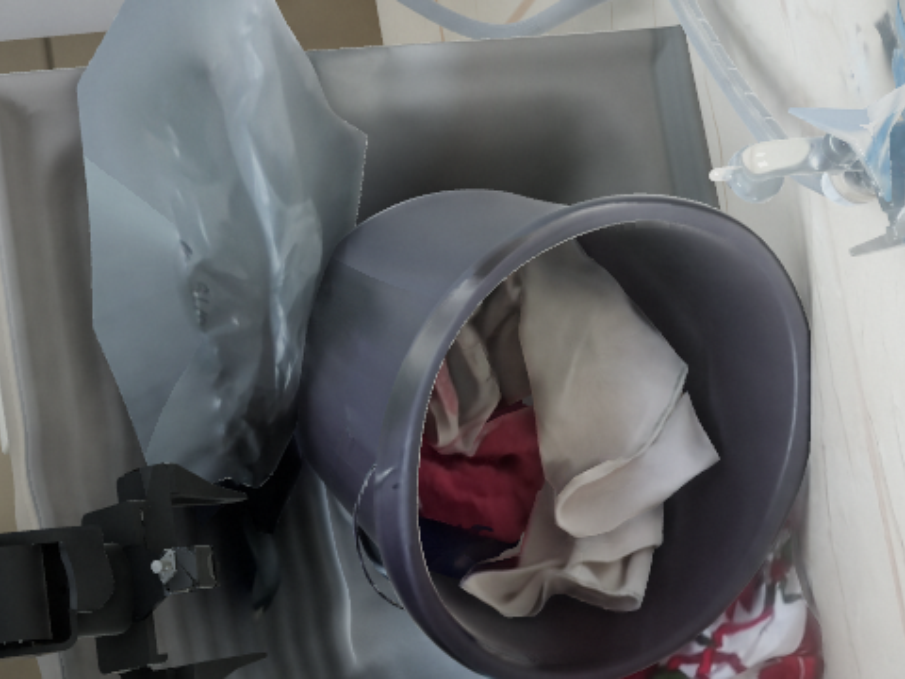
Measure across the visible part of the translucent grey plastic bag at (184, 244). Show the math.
Actual size ≈ 16.2 cm
Opposite edges: (90, 244), (337, 244)
Size in the image = 337 - 90 = 247 px
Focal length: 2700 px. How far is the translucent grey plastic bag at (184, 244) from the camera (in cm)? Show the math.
Distance = focal length * actual size / size in the image = 2700 * 16.2 / 247 = 177.1 cm
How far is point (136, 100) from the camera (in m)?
1.786
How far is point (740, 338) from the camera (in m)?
1.794
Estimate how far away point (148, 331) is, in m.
1.773
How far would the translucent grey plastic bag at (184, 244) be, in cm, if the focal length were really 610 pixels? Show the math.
Distance = focal length * actual size / size in the image = 610 * 16.2 / 247 = 40.0 cm
